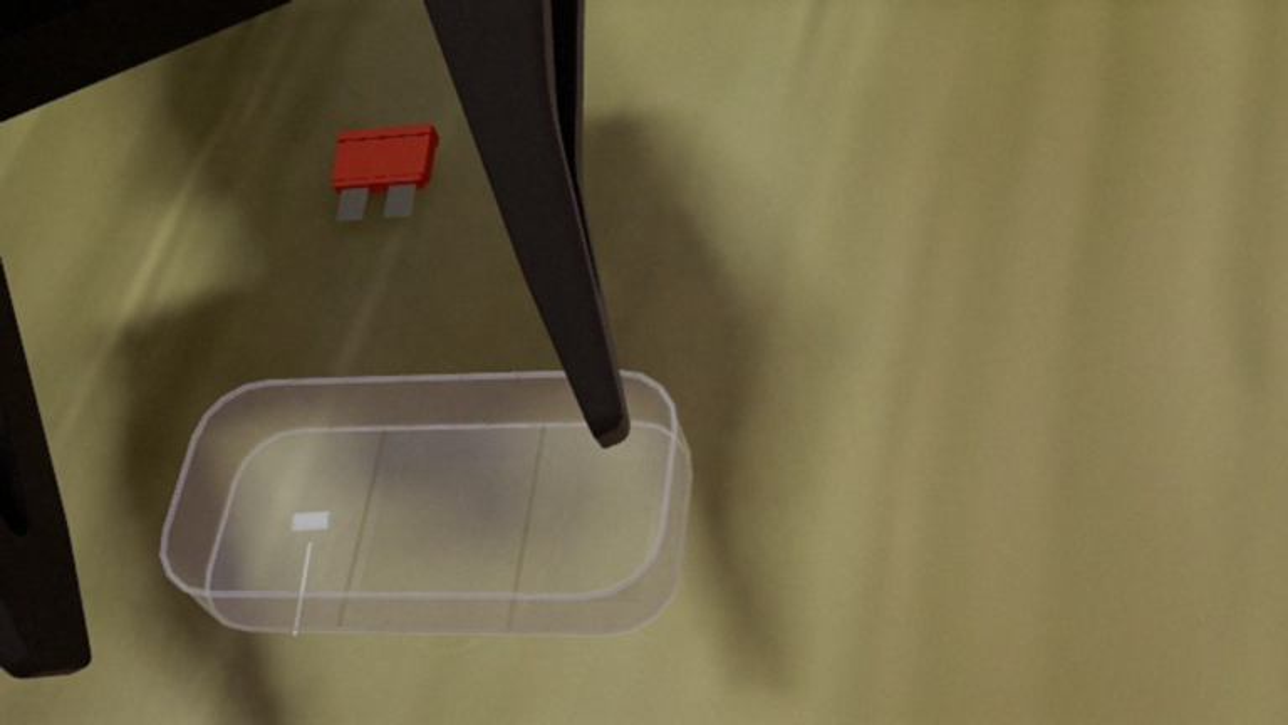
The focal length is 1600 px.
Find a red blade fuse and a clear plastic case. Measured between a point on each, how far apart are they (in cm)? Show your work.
Red blade fuse: pixel (376, 172), depth ≈ 28.5 cm
Clear plastic case: pixel (495, 544), depth ≈ 23.8 cm
Difference across the image ≈ 6.6 cm
Depth difference = 28.5 - 23.8 = 4.7 cm
Distance = √(difference across the image² + depth difference²) = √(6.6² + 4.7²) = 8.1 cm
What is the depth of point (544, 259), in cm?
15.5
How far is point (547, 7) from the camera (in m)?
0.16
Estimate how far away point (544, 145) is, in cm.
15.3
